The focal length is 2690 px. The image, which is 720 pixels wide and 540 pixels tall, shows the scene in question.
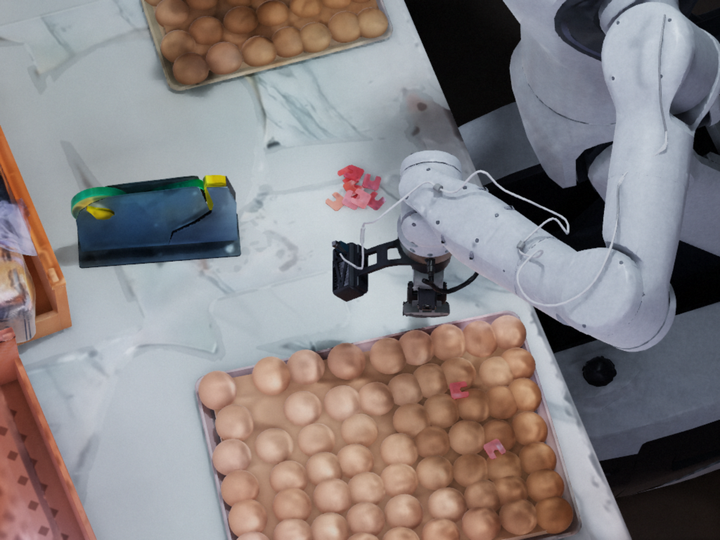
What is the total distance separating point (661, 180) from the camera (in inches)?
120.13

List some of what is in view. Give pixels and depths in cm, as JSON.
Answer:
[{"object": "baking tray", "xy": [155, 33], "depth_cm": 378.3}]

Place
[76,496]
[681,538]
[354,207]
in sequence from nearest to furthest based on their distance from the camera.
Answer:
[76,496] → [354,207] → [681,538]

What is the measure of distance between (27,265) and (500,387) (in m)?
0.656

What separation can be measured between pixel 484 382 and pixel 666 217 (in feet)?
1.779

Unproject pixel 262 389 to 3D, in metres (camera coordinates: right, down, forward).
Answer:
(-0.127, 0.156, 3.495)

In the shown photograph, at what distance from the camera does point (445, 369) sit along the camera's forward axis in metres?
3.510

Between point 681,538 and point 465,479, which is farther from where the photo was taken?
point 681,538

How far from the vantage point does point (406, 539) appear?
3385 millimetres

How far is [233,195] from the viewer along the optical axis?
3559mm

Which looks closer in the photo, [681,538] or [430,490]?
[430,490]

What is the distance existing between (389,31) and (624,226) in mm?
839

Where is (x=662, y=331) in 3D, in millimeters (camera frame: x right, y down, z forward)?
(347, 70, 3074)

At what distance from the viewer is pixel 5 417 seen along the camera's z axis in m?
3.488

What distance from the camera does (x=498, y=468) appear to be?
344.1cm

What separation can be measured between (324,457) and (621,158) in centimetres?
62.3

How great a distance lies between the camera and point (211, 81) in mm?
3744

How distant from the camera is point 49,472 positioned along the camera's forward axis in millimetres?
3451
